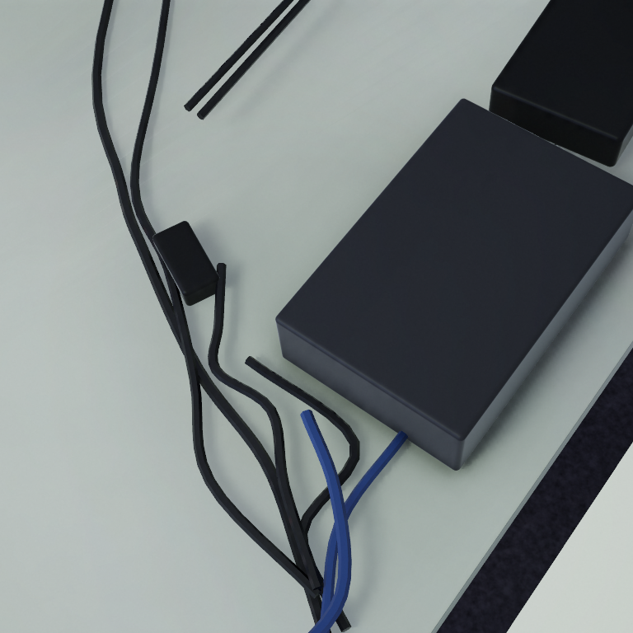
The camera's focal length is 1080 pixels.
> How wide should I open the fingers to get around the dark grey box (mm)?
130
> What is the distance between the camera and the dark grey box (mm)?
619
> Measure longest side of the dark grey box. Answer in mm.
195
